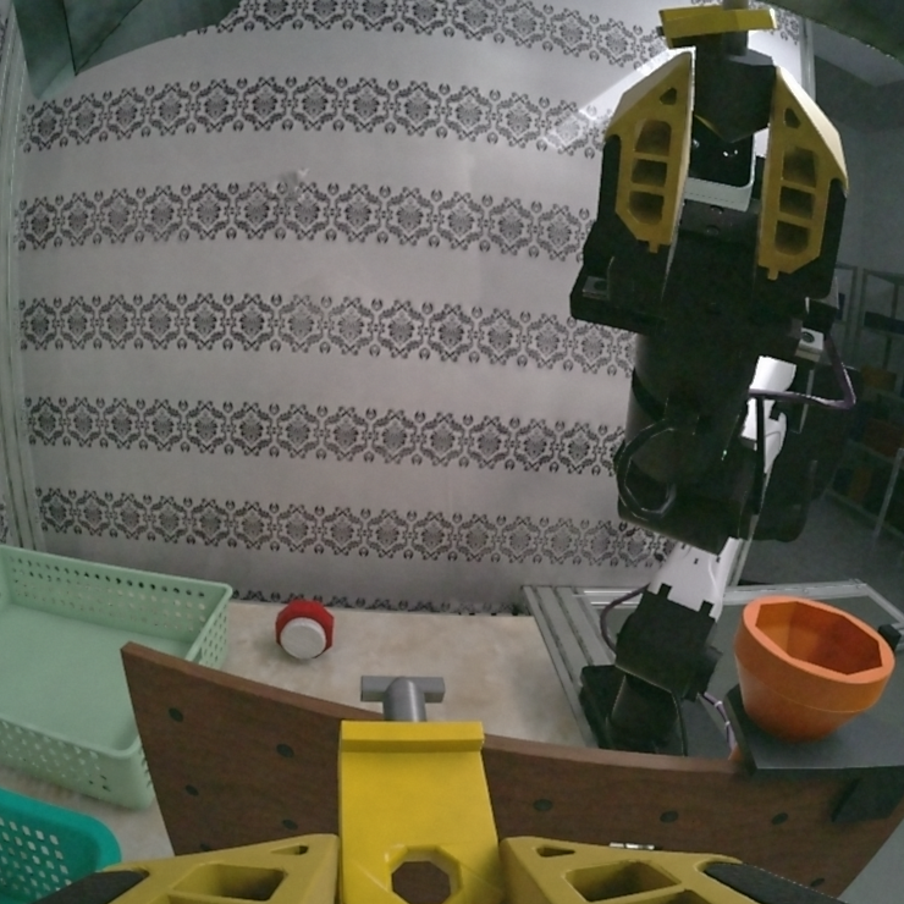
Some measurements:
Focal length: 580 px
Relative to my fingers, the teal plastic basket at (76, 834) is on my left.
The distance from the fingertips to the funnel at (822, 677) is 0.116 m.
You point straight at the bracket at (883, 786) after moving 0.148 m right and 0.036 m down.
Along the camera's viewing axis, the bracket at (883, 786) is 0.114 m out.
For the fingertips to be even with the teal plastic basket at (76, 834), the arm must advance 0.171 m.
